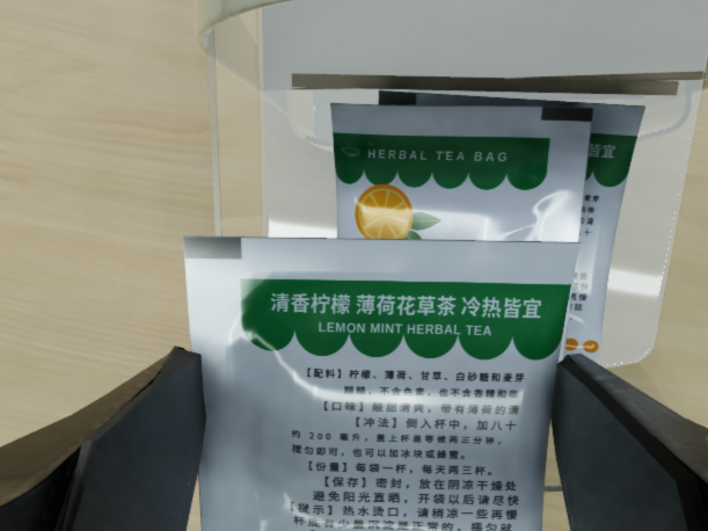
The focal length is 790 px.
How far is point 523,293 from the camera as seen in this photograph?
0.140 meters

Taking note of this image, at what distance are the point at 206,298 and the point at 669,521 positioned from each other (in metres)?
0.085

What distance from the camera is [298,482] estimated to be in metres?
0.148

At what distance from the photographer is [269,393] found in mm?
145

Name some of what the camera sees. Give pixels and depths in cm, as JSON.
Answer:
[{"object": "sachet", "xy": [392, 422], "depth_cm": 14.3}]

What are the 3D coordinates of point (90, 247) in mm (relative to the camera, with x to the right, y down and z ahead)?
(-111, -7, 333)

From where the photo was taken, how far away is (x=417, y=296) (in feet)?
0.460

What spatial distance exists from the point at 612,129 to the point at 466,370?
0.321ft

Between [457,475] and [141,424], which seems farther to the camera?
[457,475]

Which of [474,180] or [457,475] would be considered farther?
[474,180]

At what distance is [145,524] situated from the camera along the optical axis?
11.3 cm

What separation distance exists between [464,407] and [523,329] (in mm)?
18

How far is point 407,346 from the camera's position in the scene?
0.460 feet

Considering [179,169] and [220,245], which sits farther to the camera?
[179,169]

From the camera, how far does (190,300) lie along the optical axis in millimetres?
142

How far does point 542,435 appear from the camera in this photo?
146 millimetres

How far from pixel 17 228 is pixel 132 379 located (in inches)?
9.36

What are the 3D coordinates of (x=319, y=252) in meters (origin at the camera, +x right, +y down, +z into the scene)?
(-0.006, -0.002, 0.138)
